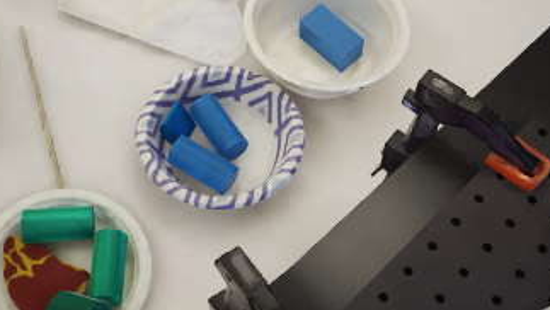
(1) So which is further, the green cylinder near (108, 268) or the white bowl near (390, 36)? Use a full sentence.
Solution: Measured from the camera, the farther of the green cylinder near (108, 268) and the white bowl near (390, 36) is the white bowl.
(2) So which is further, the point at (518, 150) or the blue cylinder near (222, 126)? Use a full sentence.
Solution: Measured from the camera, the farther of the point at (518, 150) and the blue cylinder near (222, 126) is the blue cylinder near (222, 126).
(3) So which is further, the point at (116, 24) or the point at (45, 263)? Use a full sentence.
Solution: Measured from the camera, the farther of the point at (116, 24) and the point at (45, 263) is the point at (116, 24).
